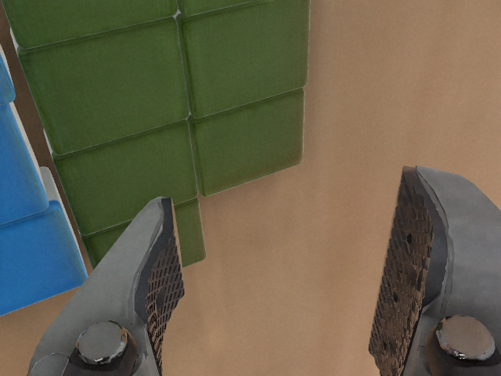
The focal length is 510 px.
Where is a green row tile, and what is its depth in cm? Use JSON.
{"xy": [117, 166], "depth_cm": 13.7}
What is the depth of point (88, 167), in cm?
13.3
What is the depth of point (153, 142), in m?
0.137
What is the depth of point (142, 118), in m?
0.131
